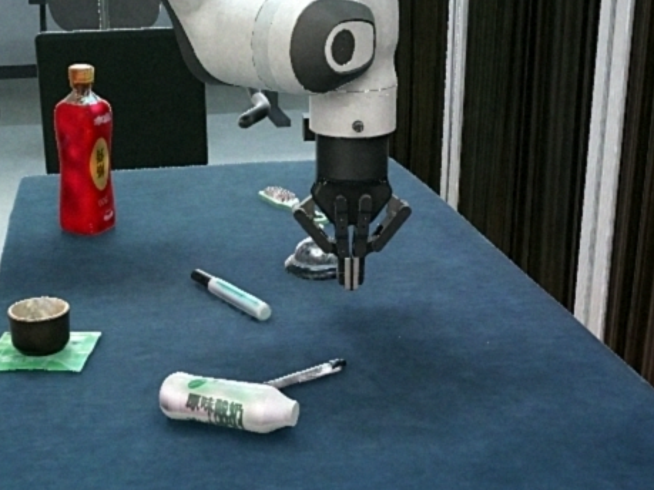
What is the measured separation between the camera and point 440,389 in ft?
3.307

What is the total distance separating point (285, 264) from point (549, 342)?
1.133 feet

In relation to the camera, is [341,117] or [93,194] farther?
[93,194]

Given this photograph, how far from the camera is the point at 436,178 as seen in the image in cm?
204.4

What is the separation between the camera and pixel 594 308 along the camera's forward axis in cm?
150.6

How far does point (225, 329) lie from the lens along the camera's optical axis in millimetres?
1137

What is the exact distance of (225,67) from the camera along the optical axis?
103.1 cm

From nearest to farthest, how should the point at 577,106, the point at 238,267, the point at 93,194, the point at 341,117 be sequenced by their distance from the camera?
the point at 341,117
the point at 238,267
the point at 93,194
the point at 577,106

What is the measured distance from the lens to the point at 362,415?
0.960 meters

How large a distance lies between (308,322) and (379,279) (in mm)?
150

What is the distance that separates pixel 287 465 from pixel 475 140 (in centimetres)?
111.2

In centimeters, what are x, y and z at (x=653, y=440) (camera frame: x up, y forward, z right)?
(-16.3, 92.0, 27.1)

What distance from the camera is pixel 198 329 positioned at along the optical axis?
44.77 inches

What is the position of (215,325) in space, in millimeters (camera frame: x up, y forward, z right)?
(-85, 1148, -117)

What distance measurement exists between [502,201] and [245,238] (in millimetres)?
548

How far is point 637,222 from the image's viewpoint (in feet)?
4.616

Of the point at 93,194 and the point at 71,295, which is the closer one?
the point at 71,295
